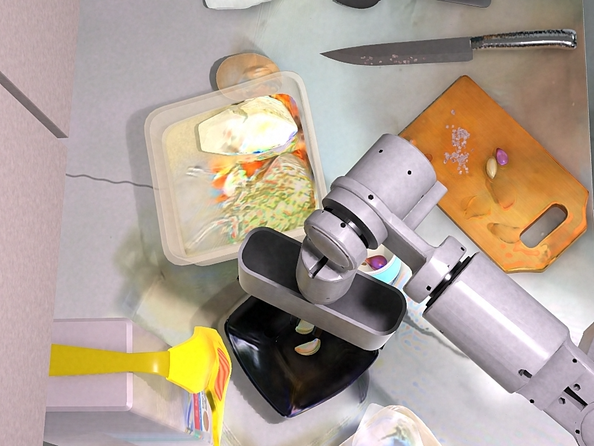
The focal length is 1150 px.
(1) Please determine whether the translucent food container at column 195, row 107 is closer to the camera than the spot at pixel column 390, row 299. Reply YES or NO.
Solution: NO
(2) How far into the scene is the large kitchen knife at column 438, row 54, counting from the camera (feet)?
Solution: 4.6ft
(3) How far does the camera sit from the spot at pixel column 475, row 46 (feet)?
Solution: 4.5ft
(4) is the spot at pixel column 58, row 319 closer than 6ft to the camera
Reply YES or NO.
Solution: YES
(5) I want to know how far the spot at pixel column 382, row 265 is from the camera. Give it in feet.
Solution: 4.3ft
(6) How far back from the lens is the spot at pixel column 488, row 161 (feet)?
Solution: 4.3ft
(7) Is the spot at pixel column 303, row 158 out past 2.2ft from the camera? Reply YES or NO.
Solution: YES
